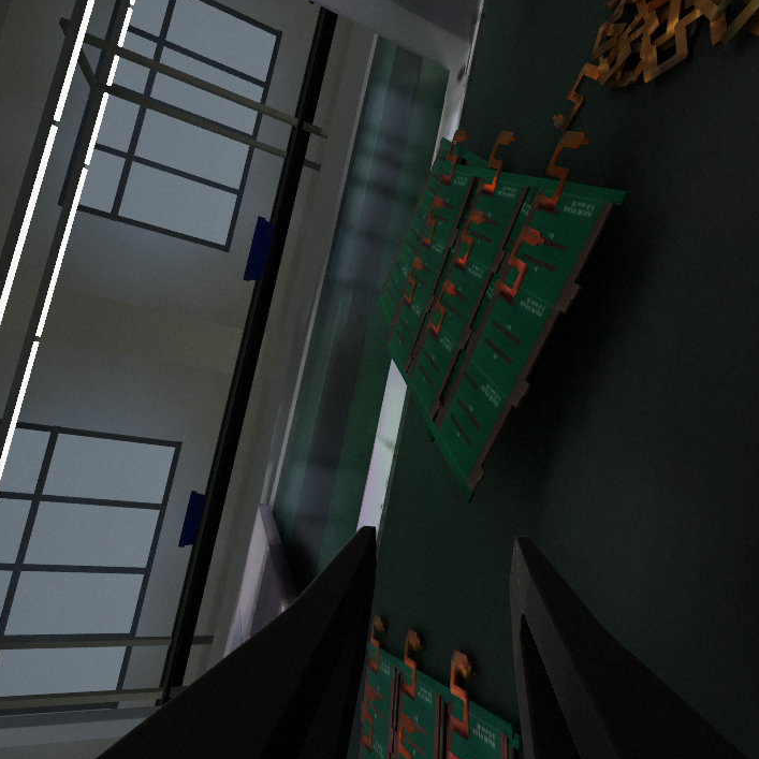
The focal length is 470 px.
<question>What's the approach distance from the fingertips to the green circuit board panel located at (564, 245), in cm?</question>
<answer>8</answer>
<question>Where is the spot at (749, 394) left-right relative to the gripper fingers, and how far, in cm?</question>
<answer>8 right</answer>
<question>Relative to my fingertips, how far to the side is the spot at (509, 11), in cm?</question>
<answer>3 right</answer>
<question>Relative move from jaws to the green panel located at (379, 735), in cm?</question>
<answer>3 left / 20 down / 7 forward</answer>
<question>how much sideways and how much vertical for the gripper to target the green circuit board panel located at (564, 245)
Measure in cm.</question>
<answer>4 right / 5 up</answer>
<question>I'm aiming for the spot at (504, 132): left or right from here?</question>
<answer>right</answer>
<question>How far forward, along the gripper's axis, is the spot at (504, 132) from the tips of the jaws, in cm?</question>
<answer>15</answer>
